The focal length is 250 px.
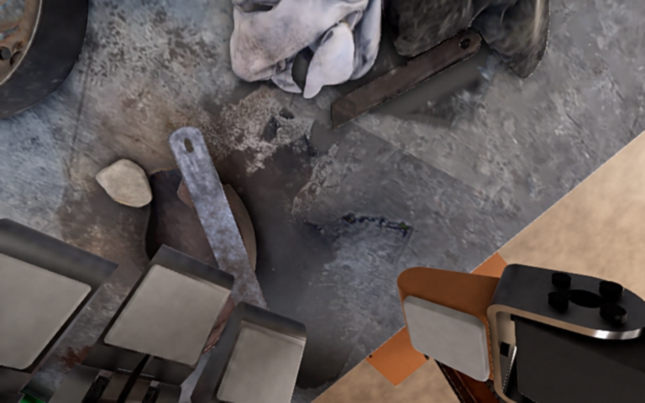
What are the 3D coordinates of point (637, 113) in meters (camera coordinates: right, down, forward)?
(0.324, -0.090, 0.255)

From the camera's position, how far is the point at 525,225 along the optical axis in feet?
0.894

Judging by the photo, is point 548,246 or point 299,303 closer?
point 299,303

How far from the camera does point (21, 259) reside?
0.063 metres

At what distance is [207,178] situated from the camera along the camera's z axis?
20.2cm

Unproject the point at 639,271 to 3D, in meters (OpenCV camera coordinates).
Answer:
(1.590, 0.352, 1.242)

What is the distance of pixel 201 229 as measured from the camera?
252 mm

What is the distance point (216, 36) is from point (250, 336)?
243 mm

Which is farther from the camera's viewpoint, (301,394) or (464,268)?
(301,394)

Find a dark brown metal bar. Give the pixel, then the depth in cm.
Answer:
(365, 101), 23.1 cm

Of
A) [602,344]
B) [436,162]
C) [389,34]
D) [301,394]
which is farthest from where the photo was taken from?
[301,394]

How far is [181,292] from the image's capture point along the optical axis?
0.081 metres

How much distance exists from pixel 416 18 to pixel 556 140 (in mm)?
193

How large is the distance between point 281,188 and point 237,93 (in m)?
0.096

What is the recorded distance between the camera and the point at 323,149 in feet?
0.798

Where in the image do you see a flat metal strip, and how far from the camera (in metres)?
(226, 232), 0.212 metres

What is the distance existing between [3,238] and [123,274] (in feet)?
0.788

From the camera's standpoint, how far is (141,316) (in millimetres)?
73

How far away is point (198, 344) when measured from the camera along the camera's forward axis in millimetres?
79
